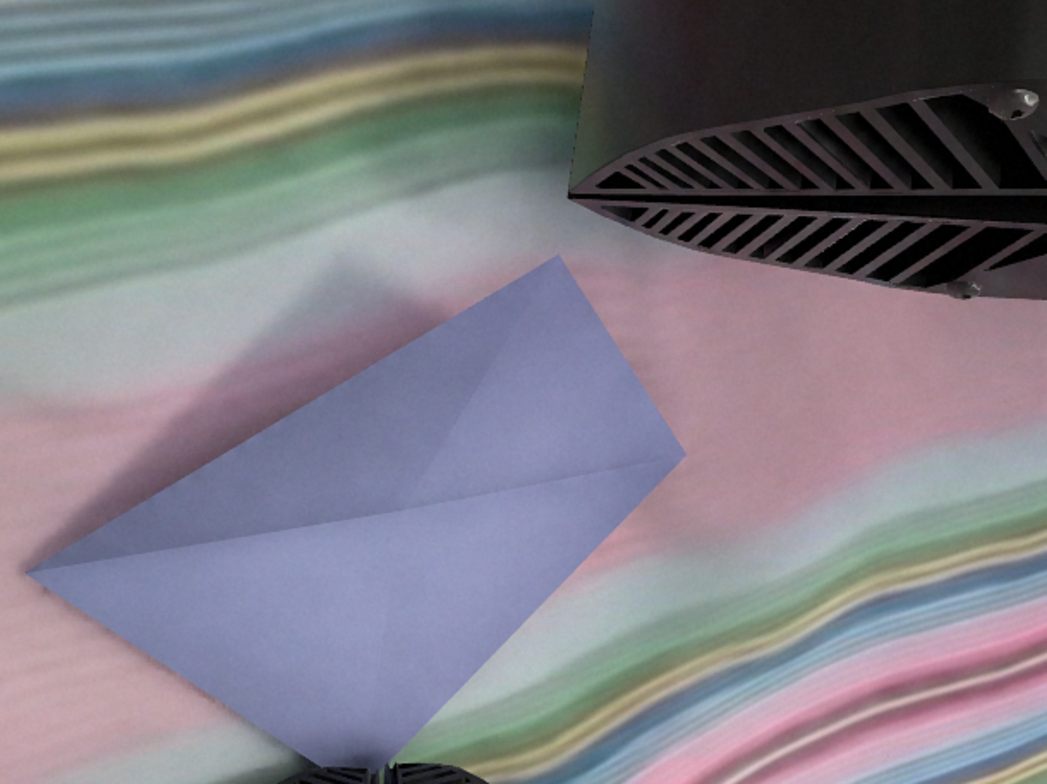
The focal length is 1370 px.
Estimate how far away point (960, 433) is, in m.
0.238
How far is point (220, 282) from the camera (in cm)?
15.4
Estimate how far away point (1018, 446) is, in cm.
24.8
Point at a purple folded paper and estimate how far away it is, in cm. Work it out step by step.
Position in the image: (498, 426)
Opposite edges: (187, 680), (653, 401)
Size in the image = sqrt((653 - 187)^2 + (680 - 401)^2) = 543 px
Physical size: about 7.1 cm
Depth = focal length * physical size / size in the image = 1370 * 7.1 / 543 = 17.9 cm
